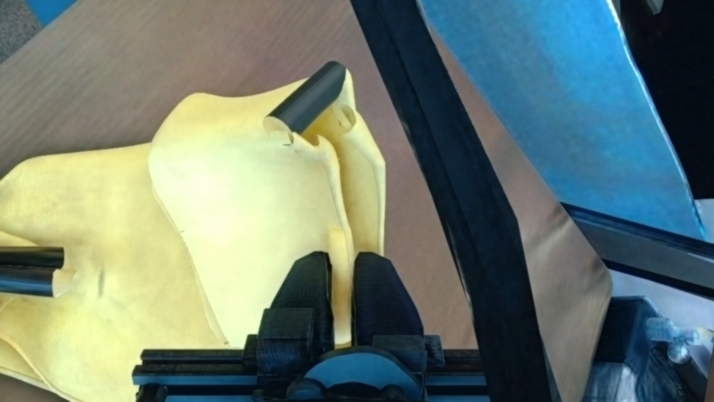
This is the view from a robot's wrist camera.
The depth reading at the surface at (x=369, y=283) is 6.8 inches.
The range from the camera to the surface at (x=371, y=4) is 1.8 inches.
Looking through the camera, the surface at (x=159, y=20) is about 11.7 inches away.
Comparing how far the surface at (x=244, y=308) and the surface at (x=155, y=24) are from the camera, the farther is the surface at (x=155, y=24).
